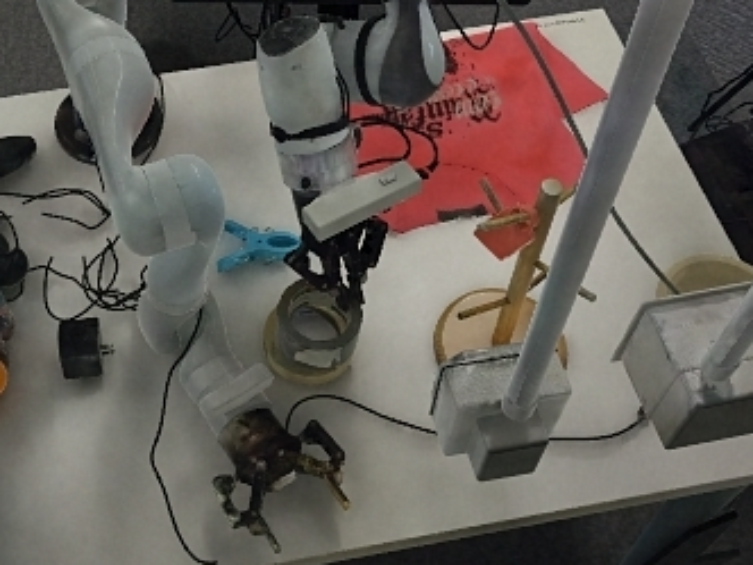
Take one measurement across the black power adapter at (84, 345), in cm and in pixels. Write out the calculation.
True size ≈ 7.3 cm
Edge pixels: (82, 317), (88, 376)
Size in pixels = √((88 - 82)² + (376 - 317)²) = 59 px
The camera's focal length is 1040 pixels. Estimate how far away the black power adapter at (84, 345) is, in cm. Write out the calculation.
Distance = focal length · true size / size in pixels = 1040 · 7.3 / 59 = 128.7 cm
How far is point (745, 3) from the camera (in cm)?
269.5
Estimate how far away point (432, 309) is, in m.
1.355
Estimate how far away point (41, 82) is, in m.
2.611
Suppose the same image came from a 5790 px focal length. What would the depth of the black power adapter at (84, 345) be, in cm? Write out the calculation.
Distance = focal length · true size / size in pixels = 5790 · 7.3 / 59 = 716.4 cm
